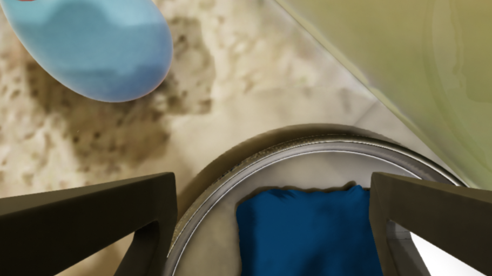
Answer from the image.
the light blue spray bottle at x=101, y=55 left-right relation to gripper = Left
the spot at x=29, y=39 left-right relation to gripper = Left
the spot at x=78, y=81 left-right relation to gripper = Left
the spot at x=363, y=156 left-right relation to gripper = Right
required vertical gripper shift to the light blue spray bottle at x=101, y=55, wrist frame = 0.025 m up
fingers to the light blue spray bottle at x=101, y=55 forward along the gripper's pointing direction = 0.107 m
up/down move to align with the spot at x=29, y=39 (tool frame) = 0.035 m up
